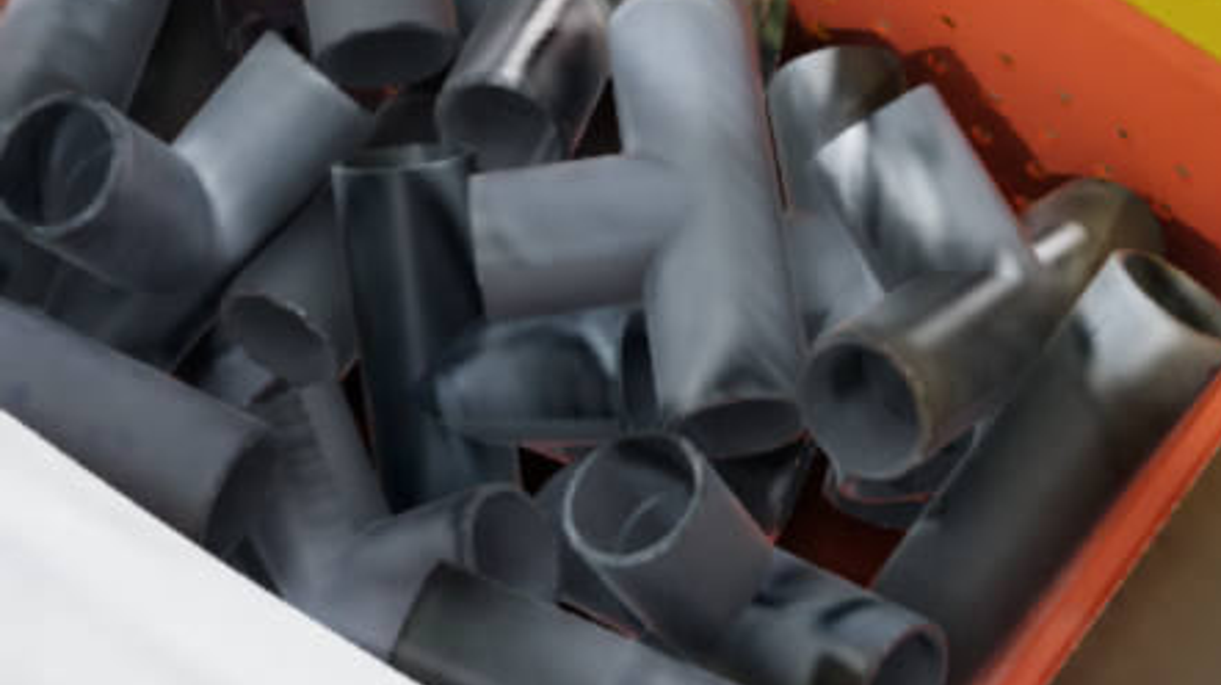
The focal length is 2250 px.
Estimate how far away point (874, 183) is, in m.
0.359
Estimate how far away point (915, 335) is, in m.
0.340
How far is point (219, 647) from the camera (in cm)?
19.4
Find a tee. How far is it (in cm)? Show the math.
Position in the image: (896, 208)
Opposite edges: (825, 146), (1026, 375)
Size in the image = √((1026 − 825)² + (375 − 146)²) = 305 px
True size ≈ 4.9 cm
Distance = focal length × true size / size in the image = 2250 × 4.9 / 305 = 36.1 cm
